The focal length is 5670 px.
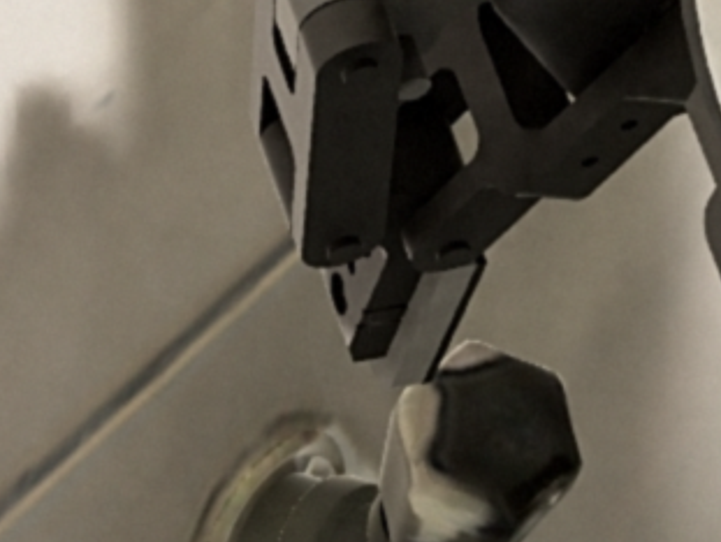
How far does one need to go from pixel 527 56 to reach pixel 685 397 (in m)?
0.26

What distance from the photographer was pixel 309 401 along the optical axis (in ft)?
3.05

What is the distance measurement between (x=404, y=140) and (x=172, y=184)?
0.09 meters

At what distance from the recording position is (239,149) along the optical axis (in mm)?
882

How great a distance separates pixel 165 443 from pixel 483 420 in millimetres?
56

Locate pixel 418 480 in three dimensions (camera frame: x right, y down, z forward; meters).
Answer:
(0.009, 0.032, 0.867)

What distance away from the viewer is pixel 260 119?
78.0cm

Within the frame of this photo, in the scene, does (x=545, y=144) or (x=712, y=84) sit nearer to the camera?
(x=712, y=84)

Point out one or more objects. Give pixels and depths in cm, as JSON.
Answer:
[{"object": "black wall tap", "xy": [297, 517], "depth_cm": 91.9}]

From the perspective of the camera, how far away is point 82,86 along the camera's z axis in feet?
2.76

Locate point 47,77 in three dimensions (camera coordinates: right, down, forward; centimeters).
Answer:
(-4.6, -2.8, 83.3)

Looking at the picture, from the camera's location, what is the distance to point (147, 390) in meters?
0.89

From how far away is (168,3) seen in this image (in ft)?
2.79

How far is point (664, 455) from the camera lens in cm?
103.8

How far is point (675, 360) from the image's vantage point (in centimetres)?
102.7

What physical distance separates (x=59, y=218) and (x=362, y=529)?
0.09 metres
